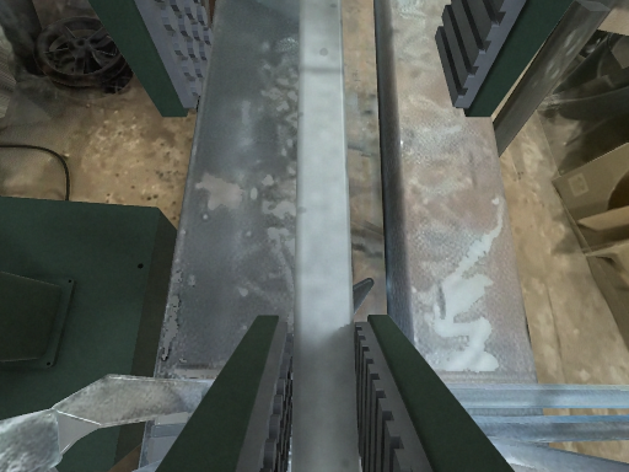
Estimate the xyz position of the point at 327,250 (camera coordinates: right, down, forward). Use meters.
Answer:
(0.003, 0.003, 0.072)

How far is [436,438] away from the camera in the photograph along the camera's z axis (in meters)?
0.034

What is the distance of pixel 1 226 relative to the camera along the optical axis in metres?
0.707

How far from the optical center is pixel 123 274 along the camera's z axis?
712 millimetres

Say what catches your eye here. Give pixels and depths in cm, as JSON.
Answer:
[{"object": "grey metal bar", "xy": [331, 359], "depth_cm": 6.5}]

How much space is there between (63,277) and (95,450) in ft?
1.162

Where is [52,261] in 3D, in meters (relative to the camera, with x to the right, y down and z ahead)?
(-0.575, 0.055, 0.700)

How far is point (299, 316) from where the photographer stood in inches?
2.66

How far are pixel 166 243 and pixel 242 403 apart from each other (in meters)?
0.870

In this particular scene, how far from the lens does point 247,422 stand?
0.119 feet

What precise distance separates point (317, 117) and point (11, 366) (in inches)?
33.40

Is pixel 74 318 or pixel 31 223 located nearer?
pixel 74 318

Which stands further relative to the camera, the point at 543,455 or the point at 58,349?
the point at 58,349

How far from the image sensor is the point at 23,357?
58.4 cm

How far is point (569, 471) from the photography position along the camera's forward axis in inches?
5.42

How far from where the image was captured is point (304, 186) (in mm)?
77

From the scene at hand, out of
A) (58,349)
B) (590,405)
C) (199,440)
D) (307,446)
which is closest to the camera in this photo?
(199,440)
